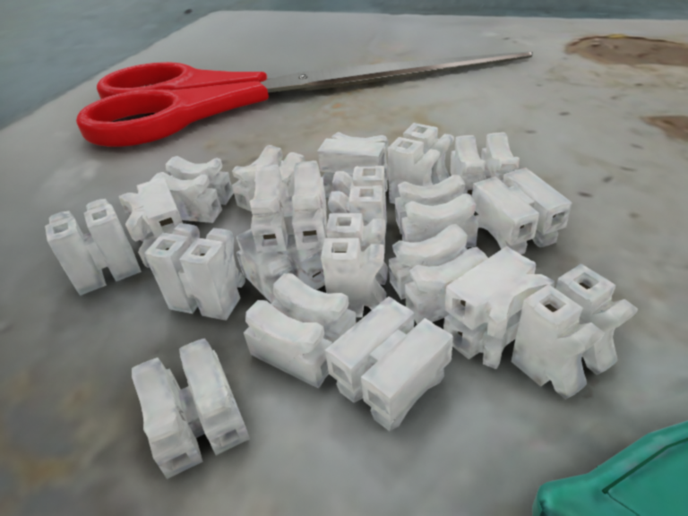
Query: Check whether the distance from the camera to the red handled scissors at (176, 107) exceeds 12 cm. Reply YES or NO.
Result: YES
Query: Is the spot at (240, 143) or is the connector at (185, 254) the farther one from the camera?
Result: spot at (240, 143)
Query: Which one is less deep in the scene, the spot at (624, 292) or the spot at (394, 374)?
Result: spot at (394, 374)
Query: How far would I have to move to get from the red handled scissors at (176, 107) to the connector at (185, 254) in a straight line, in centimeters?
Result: 11
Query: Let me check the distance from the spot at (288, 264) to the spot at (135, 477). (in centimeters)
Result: 5
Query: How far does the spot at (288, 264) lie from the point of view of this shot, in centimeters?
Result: 12
